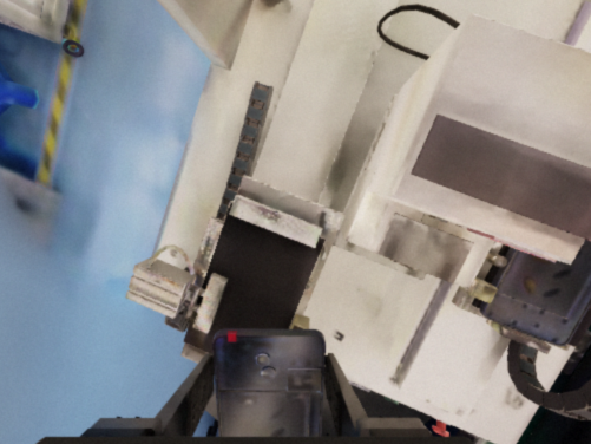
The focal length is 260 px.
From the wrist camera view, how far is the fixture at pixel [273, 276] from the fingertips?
It's 95 mm.
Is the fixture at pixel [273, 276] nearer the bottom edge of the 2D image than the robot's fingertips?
No.
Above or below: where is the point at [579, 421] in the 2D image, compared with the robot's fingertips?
In the 2D image, the point at [579, 421] is below the robot's fingertips.
